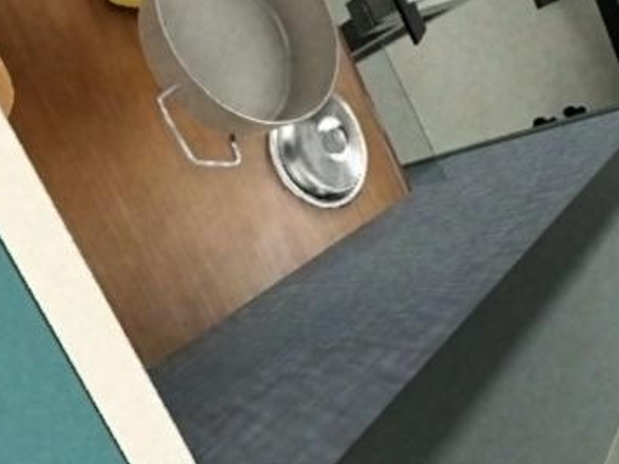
Q: how far is the surface at column 58, row 445 from the grey pot near column 236, row 34 in real life
1) 5.4 cm 2) 9.9 cm 3) 18.1 cm
A: 3) 18.1 cm
Q: Report the depth value at the surface at column 77, row 281.
1) 7.8 cm 2) 3.8 cm
A: 1) 7.8 cm
Q: Let me check the distance from the surface at column 121, row 65 to the surface at column 220, row 304.
1) 8.4 cm 2) 15.0 cm 3) 26.9 cm
A: 2) 15.0 cm
Q: Is the surface at column 293, row 18 less than 10 cm from the camera?
1) Yes 2) No
A: 2) No
